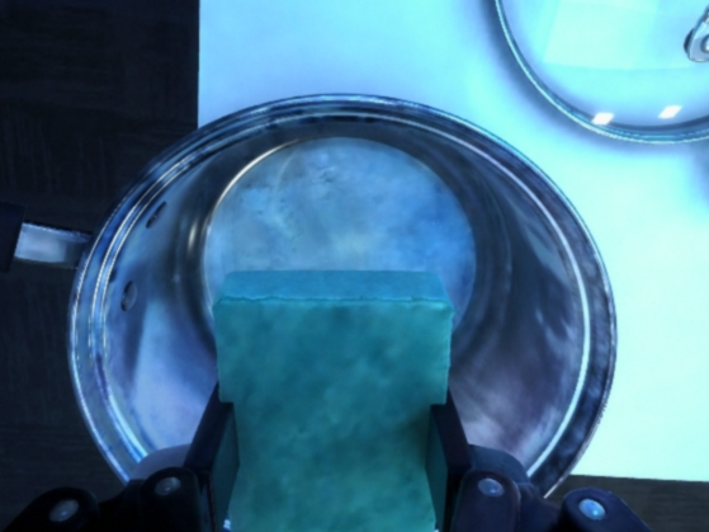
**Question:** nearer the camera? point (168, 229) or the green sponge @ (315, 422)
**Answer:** the green sponge @ (315, 422)

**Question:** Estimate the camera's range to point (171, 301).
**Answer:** approx. 24.5 centimeters

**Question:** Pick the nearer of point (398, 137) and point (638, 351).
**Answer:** point (398, 137)

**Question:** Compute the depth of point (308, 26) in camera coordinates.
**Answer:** approx. 22.7 centimeters

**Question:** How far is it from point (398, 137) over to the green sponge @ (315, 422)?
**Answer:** approx. 14.0 centimeters

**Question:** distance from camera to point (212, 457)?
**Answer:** approx. 11.8 centimeters

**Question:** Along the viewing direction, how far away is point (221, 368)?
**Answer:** approx. 13.5 centimeters

